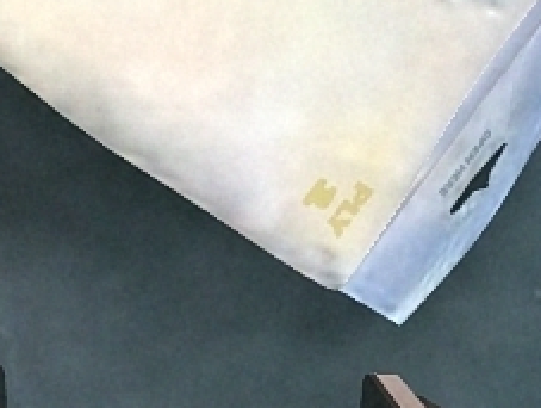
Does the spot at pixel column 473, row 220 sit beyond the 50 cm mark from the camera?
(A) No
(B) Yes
A
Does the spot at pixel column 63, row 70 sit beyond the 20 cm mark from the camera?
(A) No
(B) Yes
A
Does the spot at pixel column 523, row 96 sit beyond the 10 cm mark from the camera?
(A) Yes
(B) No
A
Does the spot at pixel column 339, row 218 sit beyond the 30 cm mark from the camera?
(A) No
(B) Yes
A
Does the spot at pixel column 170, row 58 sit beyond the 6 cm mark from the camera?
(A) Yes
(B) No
A
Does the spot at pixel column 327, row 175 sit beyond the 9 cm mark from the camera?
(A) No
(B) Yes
B
